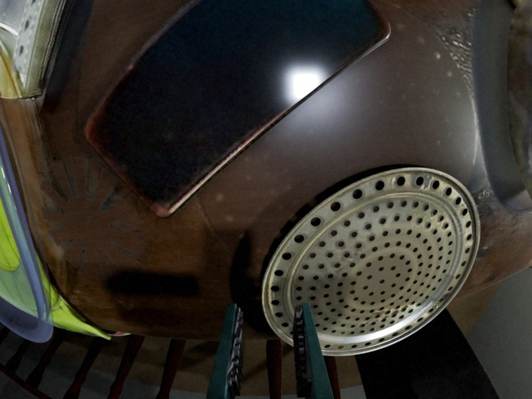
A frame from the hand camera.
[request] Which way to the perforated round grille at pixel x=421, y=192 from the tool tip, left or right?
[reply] Right
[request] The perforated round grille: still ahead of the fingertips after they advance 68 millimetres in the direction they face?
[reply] No
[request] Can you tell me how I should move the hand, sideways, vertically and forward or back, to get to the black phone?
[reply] Left by 9 millimetres, then up by 128 millimetres, then forward by 24 millimetres
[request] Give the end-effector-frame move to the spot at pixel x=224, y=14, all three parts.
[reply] Left by 20 millimetres, then up by 150 millimetres, then forward by 24 millimetres
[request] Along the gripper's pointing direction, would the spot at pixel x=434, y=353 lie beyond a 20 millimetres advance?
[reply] Yes
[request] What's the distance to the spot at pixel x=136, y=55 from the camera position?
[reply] Around 90 millimetres
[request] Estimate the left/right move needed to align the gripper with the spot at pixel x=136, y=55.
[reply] Left by 62 millimetres
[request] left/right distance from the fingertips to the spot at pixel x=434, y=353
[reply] Right by 222 millimetres
